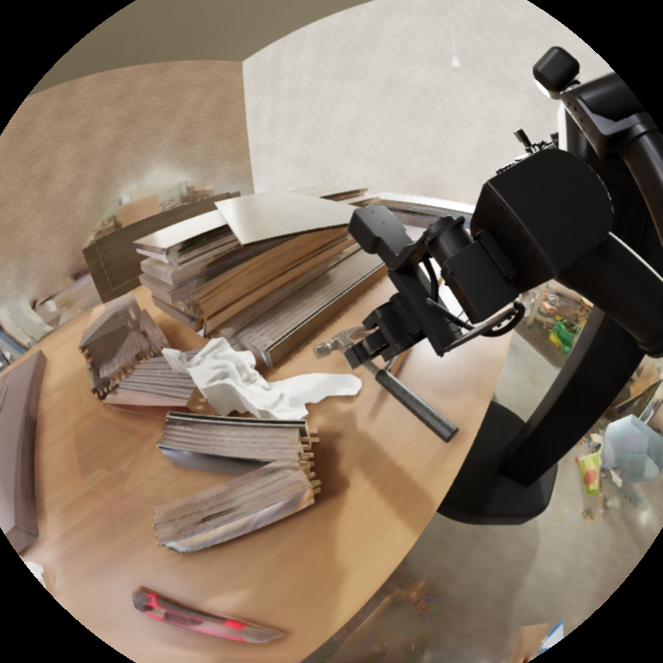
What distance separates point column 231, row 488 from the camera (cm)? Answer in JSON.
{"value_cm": 24.2}
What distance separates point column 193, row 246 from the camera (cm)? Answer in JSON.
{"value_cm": 39.9}
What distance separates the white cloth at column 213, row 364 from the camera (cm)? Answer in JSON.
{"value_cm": 36.0}
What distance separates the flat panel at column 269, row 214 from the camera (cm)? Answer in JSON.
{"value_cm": 42.7}
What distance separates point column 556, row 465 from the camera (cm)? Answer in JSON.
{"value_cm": 73.8}
